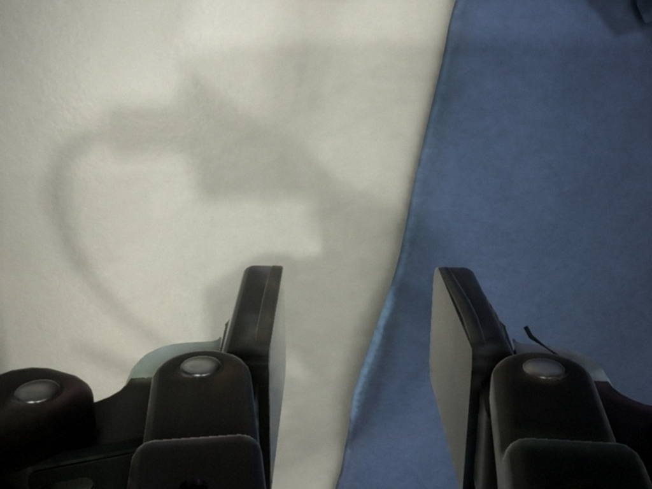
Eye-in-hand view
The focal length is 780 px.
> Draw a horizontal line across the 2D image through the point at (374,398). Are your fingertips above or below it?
Above
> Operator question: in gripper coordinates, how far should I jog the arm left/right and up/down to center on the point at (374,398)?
0.4 inches to the right; 3.0 inches down
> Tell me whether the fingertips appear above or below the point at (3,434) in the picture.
Above
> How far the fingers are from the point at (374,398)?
About 5.1 inches
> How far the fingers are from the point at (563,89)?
About 4.3 inches
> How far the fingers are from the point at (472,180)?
About 3.9 inches
